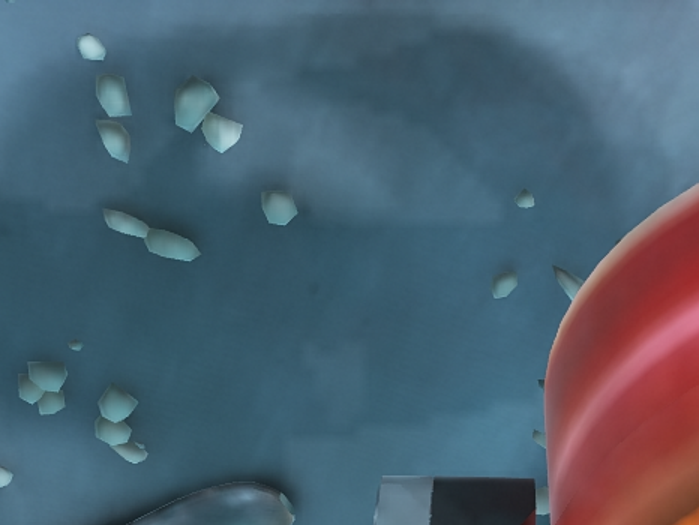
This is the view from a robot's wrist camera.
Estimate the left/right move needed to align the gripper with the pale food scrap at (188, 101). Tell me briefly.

Looks like 54 millimeters left.

